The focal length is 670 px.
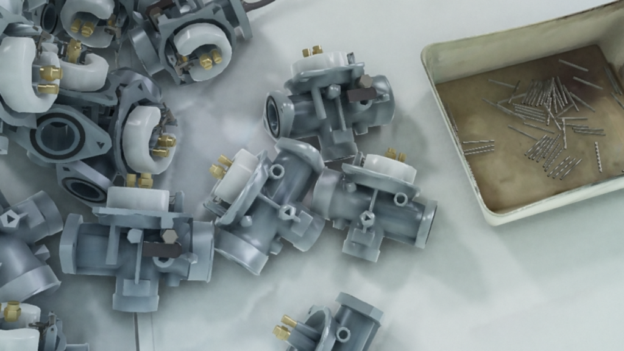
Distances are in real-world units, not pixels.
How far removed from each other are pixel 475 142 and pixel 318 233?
0.132 meters

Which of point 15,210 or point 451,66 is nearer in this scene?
point 15,210

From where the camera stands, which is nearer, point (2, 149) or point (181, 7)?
point (2, 149)

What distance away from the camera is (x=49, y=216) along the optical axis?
0.395 m

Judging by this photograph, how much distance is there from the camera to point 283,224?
0.401 m

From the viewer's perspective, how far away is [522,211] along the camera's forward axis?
0.394 metres

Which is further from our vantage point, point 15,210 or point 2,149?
point 15,210

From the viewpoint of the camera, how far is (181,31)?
424 millimetres

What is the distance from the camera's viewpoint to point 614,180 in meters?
0.402

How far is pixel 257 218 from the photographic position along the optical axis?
1.294 feet

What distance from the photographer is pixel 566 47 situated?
0.483 metres

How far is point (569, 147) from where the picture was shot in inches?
18.14

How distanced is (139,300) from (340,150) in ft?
0.495

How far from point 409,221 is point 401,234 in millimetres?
13

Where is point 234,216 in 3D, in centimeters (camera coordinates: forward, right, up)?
(38.0, -4.4, -2.3)

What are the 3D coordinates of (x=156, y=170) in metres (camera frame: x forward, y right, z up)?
(0.408, -0.095, 0.003)

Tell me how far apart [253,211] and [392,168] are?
8.6 cm
